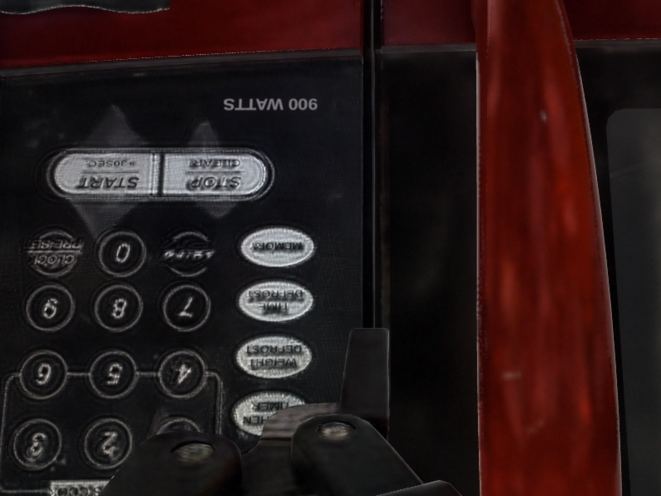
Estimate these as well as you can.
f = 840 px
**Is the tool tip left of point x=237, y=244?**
Nope

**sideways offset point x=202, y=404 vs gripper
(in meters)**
From here, 0.073 meters to the left.

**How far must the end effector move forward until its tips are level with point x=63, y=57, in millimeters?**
Around 62 millimeters to go.

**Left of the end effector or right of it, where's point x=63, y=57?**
Left, that's it.

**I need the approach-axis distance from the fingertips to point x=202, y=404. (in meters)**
About 0.023 meters, forward only.

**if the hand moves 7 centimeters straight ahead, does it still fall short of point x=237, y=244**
Nope

